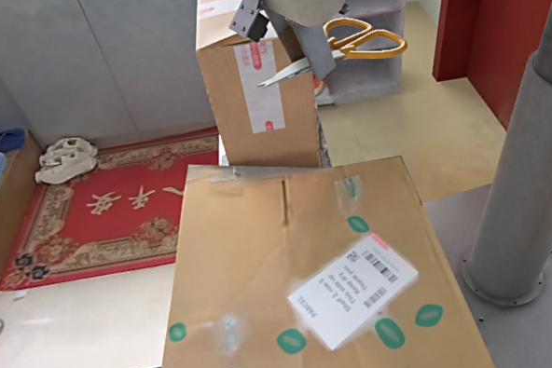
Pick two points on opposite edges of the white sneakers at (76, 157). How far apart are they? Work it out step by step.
Physical size ≈ 23.5 cm
Edges: (46, 165), (96, 152)
Apparent size = √((96 - 46)² + (165 - 152)²) = 52 px
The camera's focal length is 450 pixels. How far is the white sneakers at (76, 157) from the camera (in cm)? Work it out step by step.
Distance from the camera = focal length · physical size / apparent size = 450 · 23.5 / 52 = 203.4 cm
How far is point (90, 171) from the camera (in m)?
2.114
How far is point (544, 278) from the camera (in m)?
1.102
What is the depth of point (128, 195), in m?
1.996
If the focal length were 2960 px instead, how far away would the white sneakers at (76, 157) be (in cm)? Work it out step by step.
Distance from the camera = focal length · physical size / apparent size = 2960 · 23.5 / 52 = 1337.7 cm
